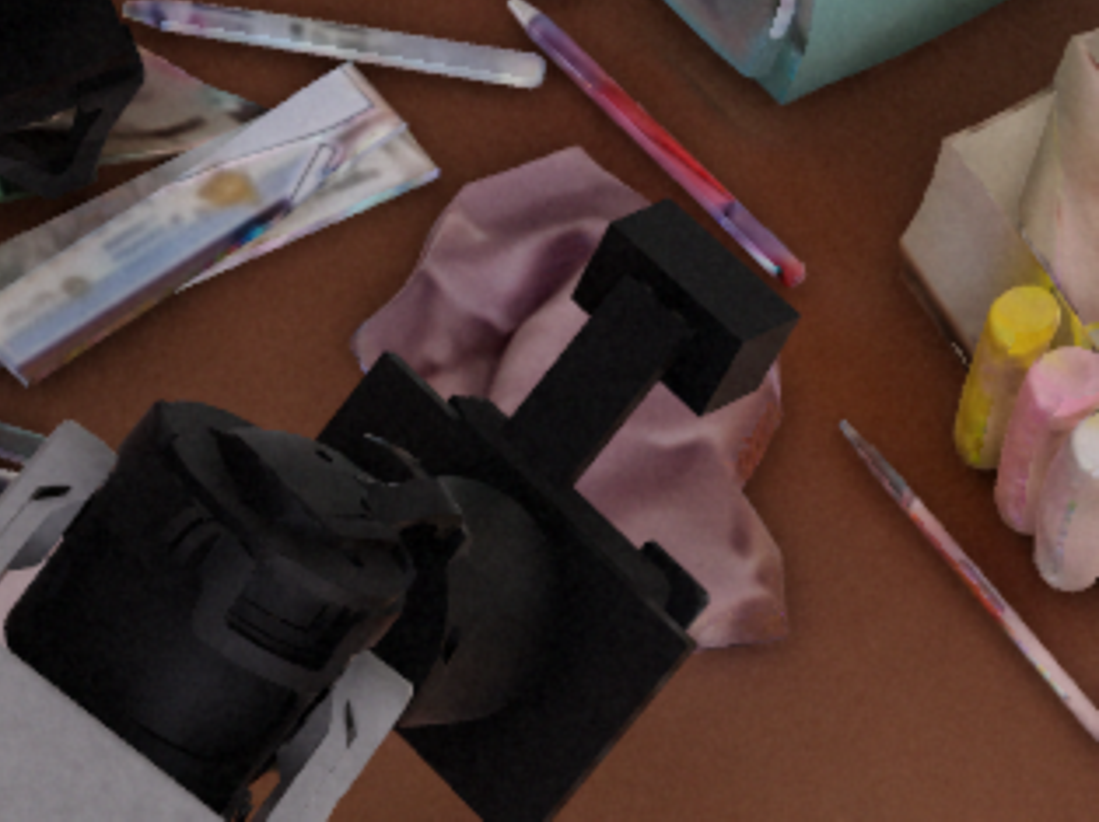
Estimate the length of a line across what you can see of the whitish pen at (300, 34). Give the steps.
Physical size ~ 13.8 cm
Edges: (123, 6), (545, 73)
Apparent size = sqrt((545 - 123)**2 + (73 - 6)**2) = 427 px
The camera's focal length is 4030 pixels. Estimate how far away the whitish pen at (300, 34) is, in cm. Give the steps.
Distance from the camera = focal length * physical size / apparent size = 4030 * 13.8 / 427 = 130.2 cm
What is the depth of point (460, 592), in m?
0.87
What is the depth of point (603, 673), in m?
0.92
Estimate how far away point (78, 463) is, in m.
0.83
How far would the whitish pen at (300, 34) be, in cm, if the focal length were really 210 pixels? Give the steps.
Distance from the camera = focal length * physical size / apparent size = 210 * 13.8 / 427 = 6.8 cm
